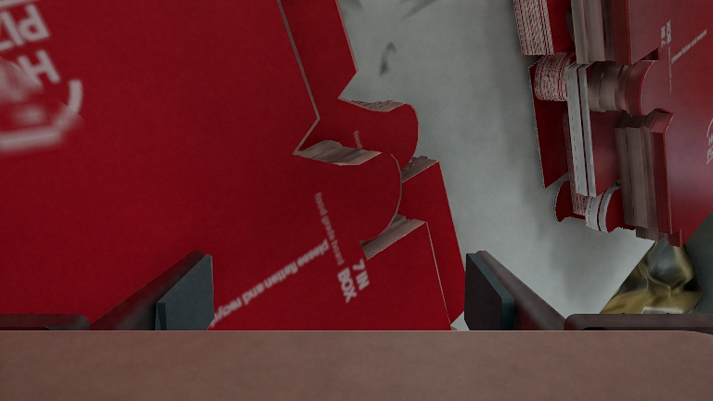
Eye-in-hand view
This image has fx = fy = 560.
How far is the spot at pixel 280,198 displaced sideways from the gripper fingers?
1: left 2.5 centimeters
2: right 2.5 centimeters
1
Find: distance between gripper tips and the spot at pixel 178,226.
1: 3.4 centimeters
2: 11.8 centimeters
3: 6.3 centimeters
3
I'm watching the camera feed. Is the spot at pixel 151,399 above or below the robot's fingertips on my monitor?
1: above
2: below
2
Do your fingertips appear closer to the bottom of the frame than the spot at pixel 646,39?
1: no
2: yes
2
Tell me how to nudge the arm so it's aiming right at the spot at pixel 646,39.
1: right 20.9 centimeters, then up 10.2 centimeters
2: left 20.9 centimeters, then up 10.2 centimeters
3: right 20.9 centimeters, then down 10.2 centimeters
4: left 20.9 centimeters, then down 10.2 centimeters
1
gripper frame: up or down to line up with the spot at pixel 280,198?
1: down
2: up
2
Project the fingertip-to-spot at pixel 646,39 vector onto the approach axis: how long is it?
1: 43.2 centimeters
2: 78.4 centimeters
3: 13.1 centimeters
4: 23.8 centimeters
4
